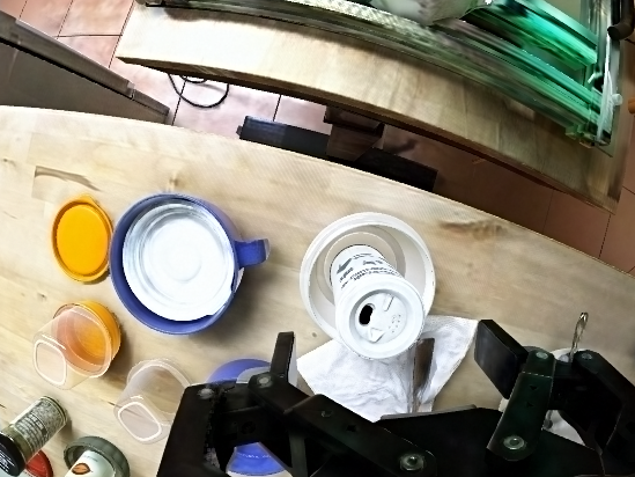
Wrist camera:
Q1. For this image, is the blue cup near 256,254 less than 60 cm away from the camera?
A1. yes

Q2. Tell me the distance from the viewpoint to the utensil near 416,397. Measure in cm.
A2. 29.5 cm

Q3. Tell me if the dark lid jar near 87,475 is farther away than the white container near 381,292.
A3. yes

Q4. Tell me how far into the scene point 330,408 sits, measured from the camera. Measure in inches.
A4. 3.4 in

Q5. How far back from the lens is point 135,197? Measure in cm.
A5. 28.8 cm

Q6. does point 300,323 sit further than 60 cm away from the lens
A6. no

